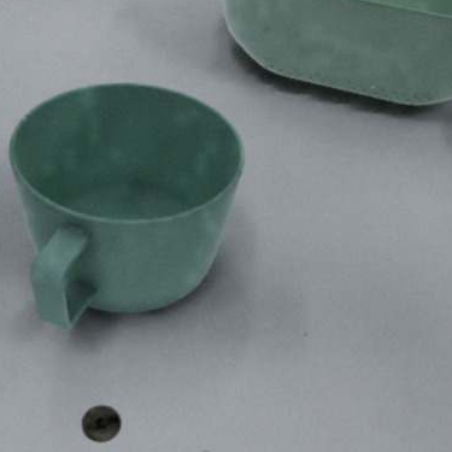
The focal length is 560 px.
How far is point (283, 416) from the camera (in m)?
0.283
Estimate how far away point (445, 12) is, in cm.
54.0
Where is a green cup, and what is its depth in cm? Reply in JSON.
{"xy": [166, 194], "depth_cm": 38.3}
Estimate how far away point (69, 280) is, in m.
0.302
